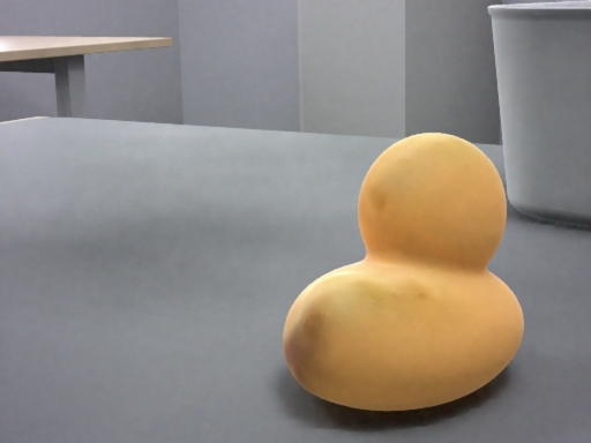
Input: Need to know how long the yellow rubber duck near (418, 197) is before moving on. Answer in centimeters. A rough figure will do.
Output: 7cm
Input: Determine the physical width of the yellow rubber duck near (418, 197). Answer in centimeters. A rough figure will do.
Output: 5cm
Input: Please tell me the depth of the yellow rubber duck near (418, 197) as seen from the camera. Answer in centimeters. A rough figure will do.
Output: 26cm
